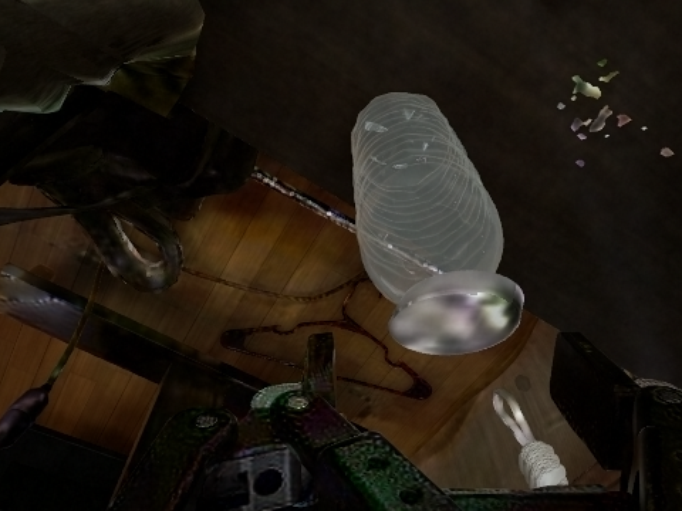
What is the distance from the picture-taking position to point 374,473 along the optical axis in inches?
3.33

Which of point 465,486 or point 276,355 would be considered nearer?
point 465,486

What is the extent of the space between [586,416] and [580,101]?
10.23 inches

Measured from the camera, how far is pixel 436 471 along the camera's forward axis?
1.034m

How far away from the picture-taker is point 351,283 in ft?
3.059

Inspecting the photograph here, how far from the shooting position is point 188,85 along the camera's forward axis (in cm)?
33.5

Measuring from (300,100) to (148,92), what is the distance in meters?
0.090

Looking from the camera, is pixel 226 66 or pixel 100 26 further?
pixel 226 66

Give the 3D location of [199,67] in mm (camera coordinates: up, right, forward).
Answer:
(113, -85, 330)

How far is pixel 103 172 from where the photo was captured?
772mm

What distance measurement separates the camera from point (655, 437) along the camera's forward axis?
9.5cm

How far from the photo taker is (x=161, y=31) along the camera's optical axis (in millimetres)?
171

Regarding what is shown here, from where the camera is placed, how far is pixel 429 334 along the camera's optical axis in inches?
7.14

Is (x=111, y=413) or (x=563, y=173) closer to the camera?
(x=563, y=173)

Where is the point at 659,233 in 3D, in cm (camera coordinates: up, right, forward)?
(1.6, 22.8, 38.8)

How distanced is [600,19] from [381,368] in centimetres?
80.7

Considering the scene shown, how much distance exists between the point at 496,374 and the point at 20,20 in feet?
3.403
